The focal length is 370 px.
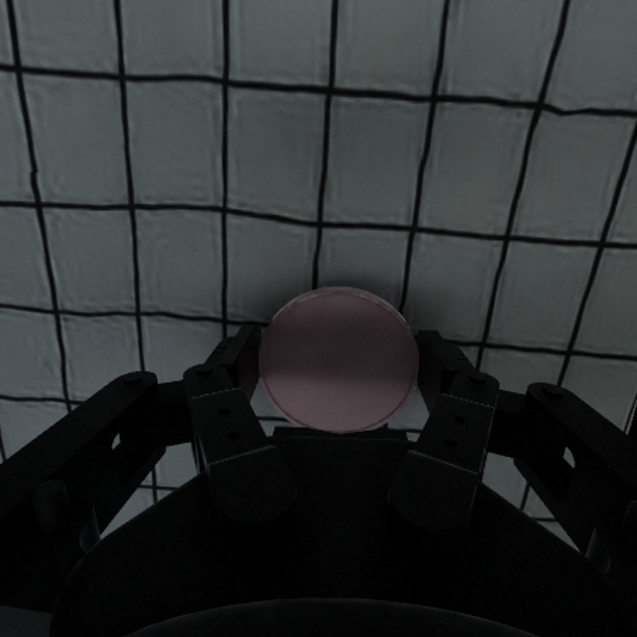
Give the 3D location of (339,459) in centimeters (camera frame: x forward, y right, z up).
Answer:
(7.8, 0.5, -3.1)

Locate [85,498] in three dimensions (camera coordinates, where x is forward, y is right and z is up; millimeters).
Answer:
(77, -47, -38)

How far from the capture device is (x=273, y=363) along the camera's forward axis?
15.2 centimetres

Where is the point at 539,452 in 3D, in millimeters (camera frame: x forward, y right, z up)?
(101, 60, -39)

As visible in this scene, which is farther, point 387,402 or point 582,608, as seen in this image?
point 387,402

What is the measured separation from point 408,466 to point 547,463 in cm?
6.1

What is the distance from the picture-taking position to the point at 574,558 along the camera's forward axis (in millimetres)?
57

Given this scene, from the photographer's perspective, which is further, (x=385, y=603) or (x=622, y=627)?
(x=622, y=627)

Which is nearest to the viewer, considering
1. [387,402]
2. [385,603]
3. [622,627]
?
[385,603]

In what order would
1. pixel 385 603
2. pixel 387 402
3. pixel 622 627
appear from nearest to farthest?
pixel 385 603 → pixel 622 627 → pixel 387 402

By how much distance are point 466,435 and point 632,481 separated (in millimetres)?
31

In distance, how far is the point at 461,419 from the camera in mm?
82

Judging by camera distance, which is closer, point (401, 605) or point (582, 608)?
point (401, 605)

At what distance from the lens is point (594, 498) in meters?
0.079

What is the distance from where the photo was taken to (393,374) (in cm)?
15.1

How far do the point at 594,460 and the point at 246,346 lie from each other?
10.0cm

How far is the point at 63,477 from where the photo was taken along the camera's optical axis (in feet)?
0.248

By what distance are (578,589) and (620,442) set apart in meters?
0.043

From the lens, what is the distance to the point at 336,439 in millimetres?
84

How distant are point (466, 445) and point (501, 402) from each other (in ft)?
0.129

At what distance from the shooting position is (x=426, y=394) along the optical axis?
0.442 feet

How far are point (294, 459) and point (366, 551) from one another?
0.078ft

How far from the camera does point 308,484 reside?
0.072m
